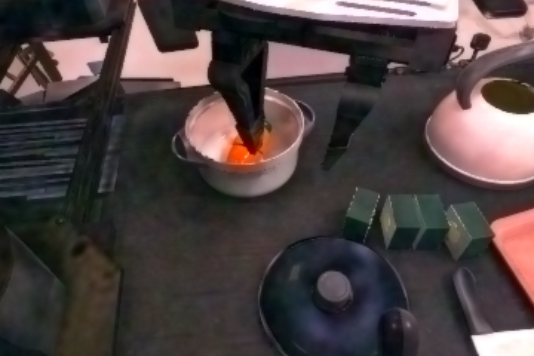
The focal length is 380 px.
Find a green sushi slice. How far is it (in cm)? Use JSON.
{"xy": [398, 220], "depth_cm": 32.4}
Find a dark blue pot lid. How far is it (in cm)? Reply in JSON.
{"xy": [327, 337], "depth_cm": 28.8}
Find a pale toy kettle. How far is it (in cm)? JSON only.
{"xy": [491, 152], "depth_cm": 36.0}
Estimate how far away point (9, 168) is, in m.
0.439
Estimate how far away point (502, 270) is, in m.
0.330
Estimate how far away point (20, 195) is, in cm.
41.2
